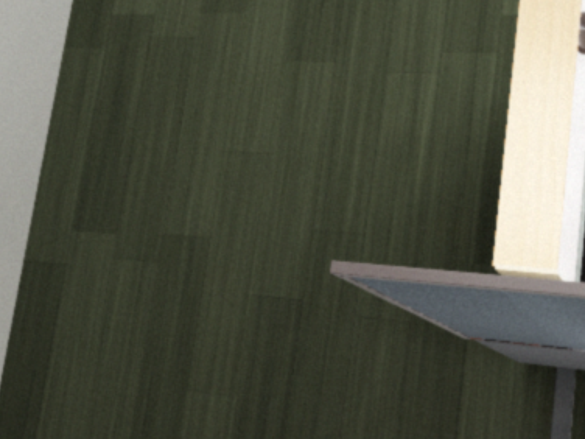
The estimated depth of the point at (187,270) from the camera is 267 cm.
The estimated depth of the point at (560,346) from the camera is 179 cm.
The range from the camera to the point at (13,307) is 282 cm.
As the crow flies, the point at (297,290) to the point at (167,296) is 34 cm.
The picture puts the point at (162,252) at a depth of 270 cm.
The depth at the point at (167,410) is 261 cm.
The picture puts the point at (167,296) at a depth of 268 cm.
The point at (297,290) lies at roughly 256 cm from the camera.
